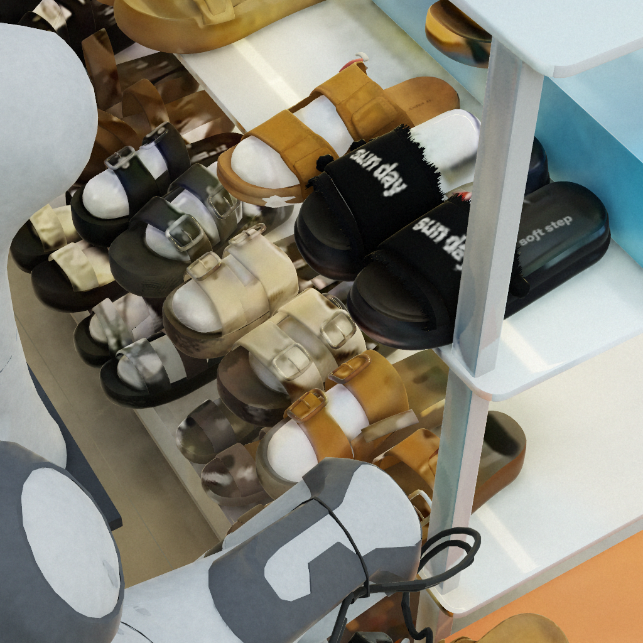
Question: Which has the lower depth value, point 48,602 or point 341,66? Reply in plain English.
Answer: Checking point 48,602 against point 341,66, the one with less depth is point 48,602.

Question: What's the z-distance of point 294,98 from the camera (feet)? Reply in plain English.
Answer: Measured from the camera, point 294,98 is 4.5 ft away.

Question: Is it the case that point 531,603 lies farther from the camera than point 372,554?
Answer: yep

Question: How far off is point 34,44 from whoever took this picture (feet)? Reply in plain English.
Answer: The estimated depth of point 34,44 from the camera is 2.6 ft.

